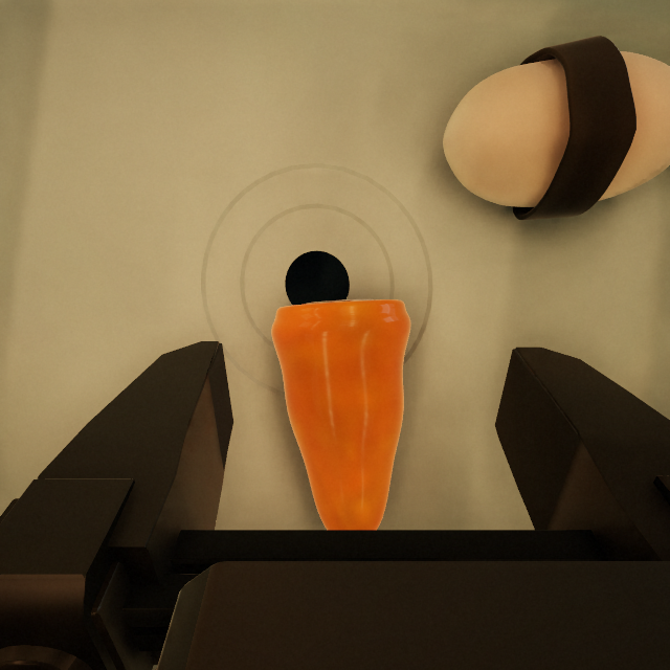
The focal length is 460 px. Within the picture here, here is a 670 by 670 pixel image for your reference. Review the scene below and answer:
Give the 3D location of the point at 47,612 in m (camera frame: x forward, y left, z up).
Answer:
(0.044, 0.028, -0.027)

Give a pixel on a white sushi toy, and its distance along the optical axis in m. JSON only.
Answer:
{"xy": [608, 127], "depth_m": 0.086}

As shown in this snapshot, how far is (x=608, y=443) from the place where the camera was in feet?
0.20

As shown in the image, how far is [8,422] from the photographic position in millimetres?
121

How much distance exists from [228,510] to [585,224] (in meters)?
0.12

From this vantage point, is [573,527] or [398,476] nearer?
[573,527]

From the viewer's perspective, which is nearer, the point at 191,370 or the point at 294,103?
the point at 191,370

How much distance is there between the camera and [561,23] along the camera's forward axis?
12.2cm

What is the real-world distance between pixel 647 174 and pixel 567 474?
2.95 inches

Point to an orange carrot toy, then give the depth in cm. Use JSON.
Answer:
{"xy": [363, 378], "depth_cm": 9.5}

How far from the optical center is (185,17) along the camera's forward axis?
0.12 m

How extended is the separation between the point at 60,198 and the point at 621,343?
0.16 metres

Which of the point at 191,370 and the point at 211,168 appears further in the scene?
the point at 211,168

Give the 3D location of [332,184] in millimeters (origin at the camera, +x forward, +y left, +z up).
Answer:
(123, 1, 41)

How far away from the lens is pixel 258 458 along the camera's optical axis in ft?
0.40

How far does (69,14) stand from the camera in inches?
4.75

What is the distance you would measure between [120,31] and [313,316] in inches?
3.80

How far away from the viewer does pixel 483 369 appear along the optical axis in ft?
0.40

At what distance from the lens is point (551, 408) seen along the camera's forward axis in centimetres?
7.0
